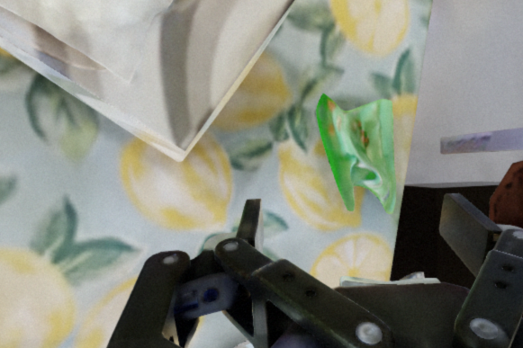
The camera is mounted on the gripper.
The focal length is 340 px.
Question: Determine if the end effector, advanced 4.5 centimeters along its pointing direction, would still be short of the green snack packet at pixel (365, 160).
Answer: yes

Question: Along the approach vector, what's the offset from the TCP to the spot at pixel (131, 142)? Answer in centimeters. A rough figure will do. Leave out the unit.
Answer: 6

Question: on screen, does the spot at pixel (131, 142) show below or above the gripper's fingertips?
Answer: above

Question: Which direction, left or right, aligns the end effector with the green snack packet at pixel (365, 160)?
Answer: right

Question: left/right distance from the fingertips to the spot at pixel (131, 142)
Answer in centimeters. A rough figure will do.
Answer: 13 left

